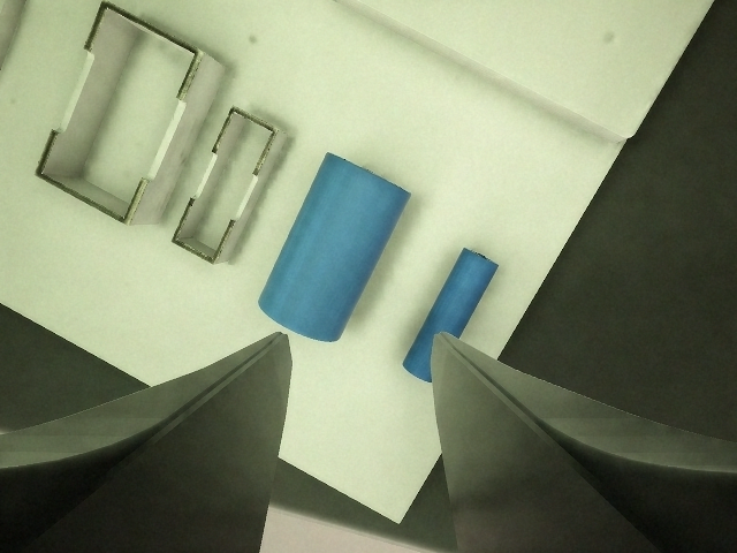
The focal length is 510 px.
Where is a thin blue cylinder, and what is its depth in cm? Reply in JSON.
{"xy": [448, 301], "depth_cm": 18.2}
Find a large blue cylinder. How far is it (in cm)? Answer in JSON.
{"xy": [299, 281], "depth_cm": 16.7}
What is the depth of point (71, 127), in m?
0.187
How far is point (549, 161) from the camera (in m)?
0.185
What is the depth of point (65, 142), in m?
0.188
